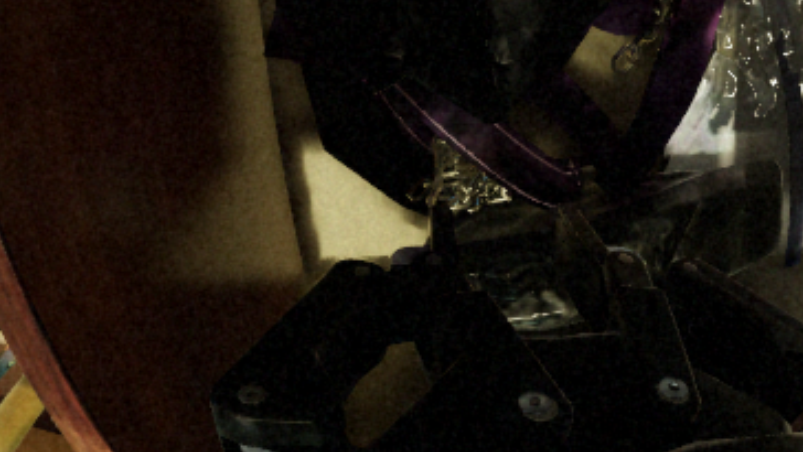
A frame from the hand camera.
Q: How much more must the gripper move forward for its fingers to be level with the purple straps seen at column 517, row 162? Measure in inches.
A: 1.6 in
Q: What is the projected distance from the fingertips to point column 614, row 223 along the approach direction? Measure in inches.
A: 0.7 in
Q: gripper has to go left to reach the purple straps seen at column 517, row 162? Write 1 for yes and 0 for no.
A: 0
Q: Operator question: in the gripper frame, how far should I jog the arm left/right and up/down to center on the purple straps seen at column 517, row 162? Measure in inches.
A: right 0.5 in; up 0.5 in
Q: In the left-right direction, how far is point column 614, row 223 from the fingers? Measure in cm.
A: right 5.3 cm
